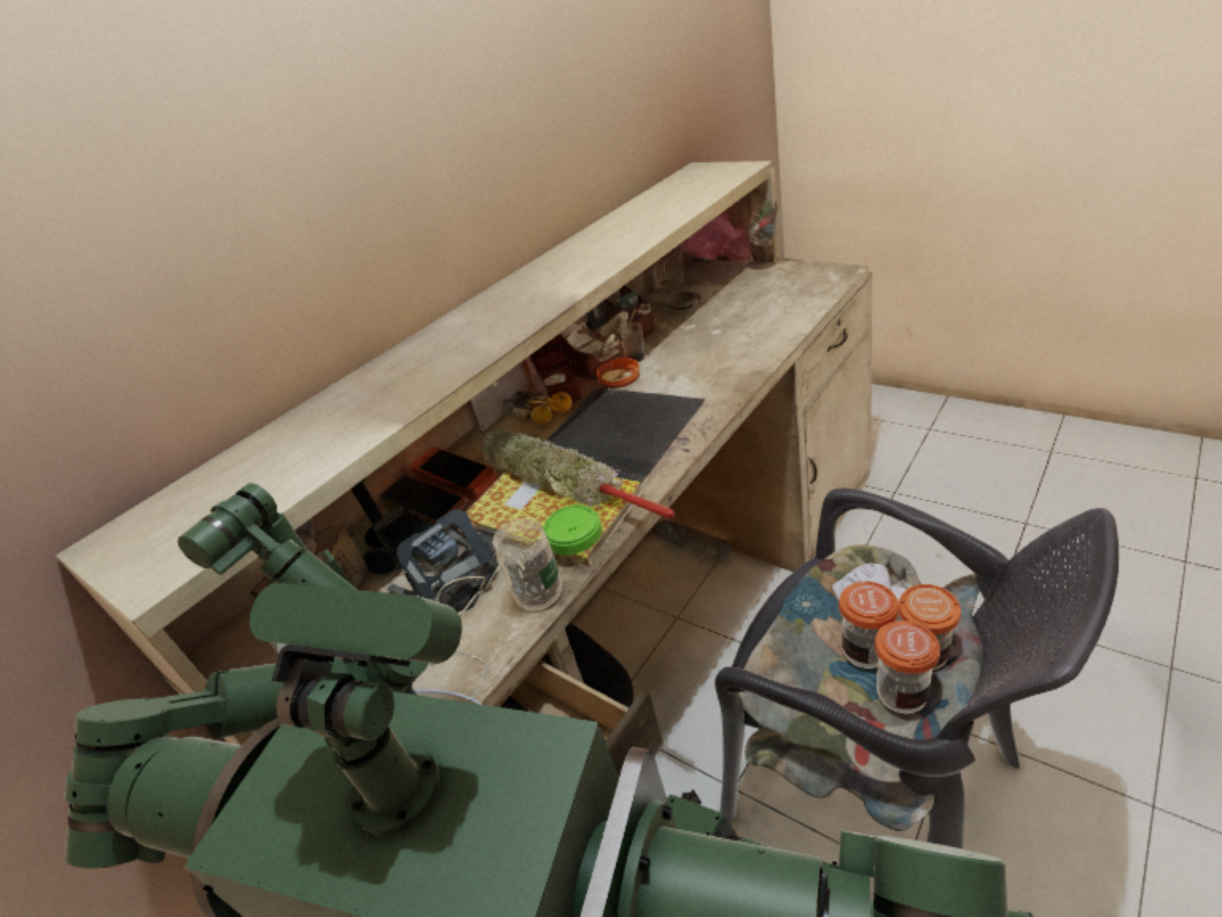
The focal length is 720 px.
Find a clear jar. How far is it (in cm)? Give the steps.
Pixel: (532, 572)
Opposite edges: (511, 520), (546, 608)
Size in pixels = √((546 − 511)² + (608 − 520)²) = 95 px
Physical size ≈ 16.6 cm
Depth = focal length × physical size / size in pixels = 720 × 16.6 / 95 = 125.8 cm
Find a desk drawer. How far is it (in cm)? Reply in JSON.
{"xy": [852, 317], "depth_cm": 208.7}
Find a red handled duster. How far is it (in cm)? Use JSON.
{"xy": [573, 470], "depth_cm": 141.9}
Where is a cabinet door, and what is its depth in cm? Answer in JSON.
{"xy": [847, 460], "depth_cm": 234.1}
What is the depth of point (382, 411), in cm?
132.5
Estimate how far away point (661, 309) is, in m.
2.15
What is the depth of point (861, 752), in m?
1.30
